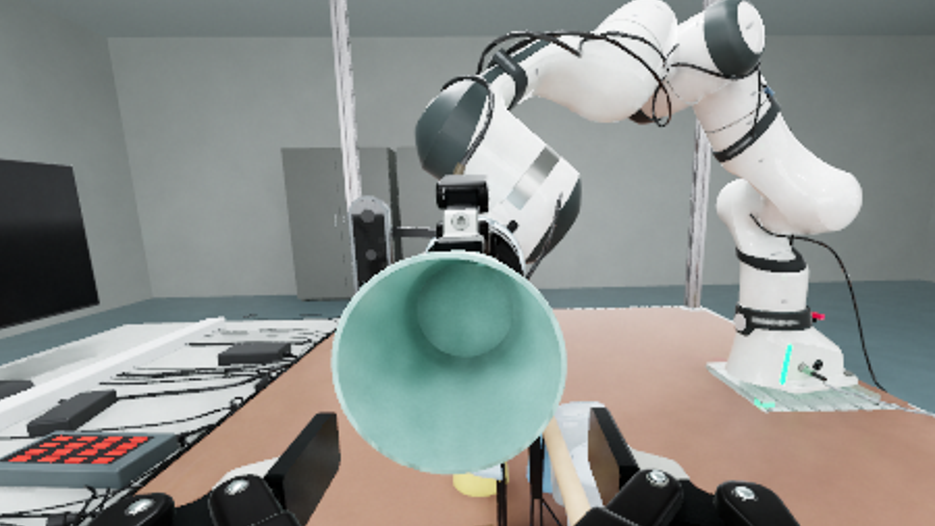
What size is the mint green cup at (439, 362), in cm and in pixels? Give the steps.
Actual span ≈ 7.4 cm
Edges: (332, 362), (567, 362)
Apparent span = 567 − 332 = 235 px
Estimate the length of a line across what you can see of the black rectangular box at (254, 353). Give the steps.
Actual span ≈ 15.1 cm
Edges: (216, 355), (282, 352)
Apparent span = √((282 − 216)² + (355 − 352)²) = 66 px
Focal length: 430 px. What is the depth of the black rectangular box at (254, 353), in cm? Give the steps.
Distance = focal length × actual span / apparent span = 430 × 15.1 / 66 = 98.4 cm
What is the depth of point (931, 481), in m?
0.55
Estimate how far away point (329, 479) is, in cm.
14.1
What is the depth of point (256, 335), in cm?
127.7
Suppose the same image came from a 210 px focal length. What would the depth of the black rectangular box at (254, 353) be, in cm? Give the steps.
Distance = focal length × actual span / apparent span = 210 × 15.1 / 66 = 48.0 cm
